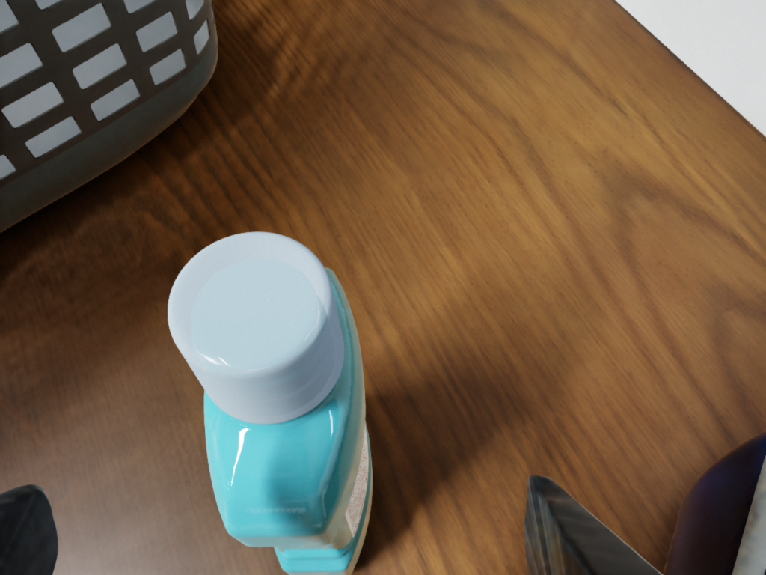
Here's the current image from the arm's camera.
Horizontal and vertical move so the jaws point at point (185, 78)?
1: 0.09 m right / 0.05 m down
2: 0.09 m left / 0.05 m up
3: 0.09 m left / 0.05 m down
4: 0.09 m right / 0.05 m up
2
If I want the fingers aimed exactly at point (616, 158), how do I shift them without going forward?
1: 0.15 m right / 0.00 m up
2: 0.15 m left / 0.00 m up
1
In gripper-forward terms, how far away is point (587, 487) from the tips?
1: 0.22 m
2: 0.14 m
2
How big is the sideways gap from the hand to point (587, 487), and which way?
1: 0.11 m right
2: 0.11 m left
1
